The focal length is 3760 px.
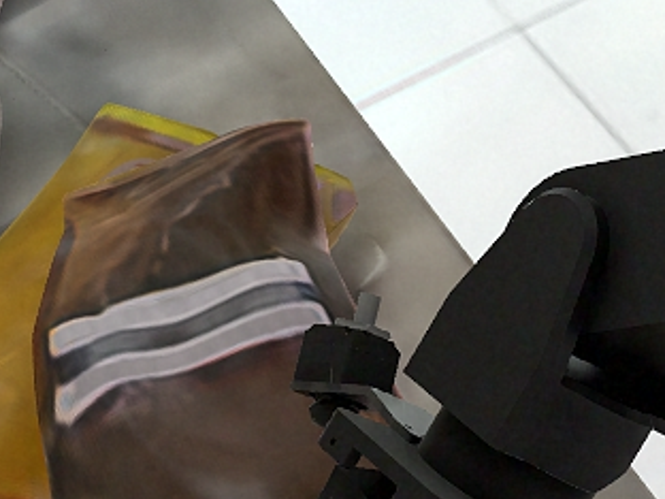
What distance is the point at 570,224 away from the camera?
3.838 feet

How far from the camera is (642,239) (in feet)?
3.80

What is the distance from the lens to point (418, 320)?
4.634 feet

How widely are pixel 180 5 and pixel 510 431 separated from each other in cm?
50.3

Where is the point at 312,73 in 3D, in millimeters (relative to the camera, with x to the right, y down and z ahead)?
(-8, -73, 1556)

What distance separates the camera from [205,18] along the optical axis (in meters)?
1.61

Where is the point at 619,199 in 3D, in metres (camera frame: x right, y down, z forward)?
(0.089, -0.016, 1.171)

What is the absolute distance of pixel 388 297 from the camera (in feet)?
4.69

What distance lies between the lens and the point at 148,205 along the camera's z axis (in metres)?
1.40

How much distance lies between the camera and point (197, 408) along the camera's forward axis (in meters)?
1.33

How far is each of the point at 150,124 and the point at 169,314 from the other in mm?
164

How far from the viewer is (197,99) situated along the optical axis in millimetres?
1567

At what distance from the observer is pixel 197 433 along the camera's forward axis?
132.1 centimetres

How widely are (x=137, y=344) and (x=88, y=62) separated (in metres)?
0.29

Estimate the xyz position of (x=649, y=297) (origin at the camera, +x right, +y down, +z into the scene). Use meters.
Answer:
(0.097, 0.015, 1.150)
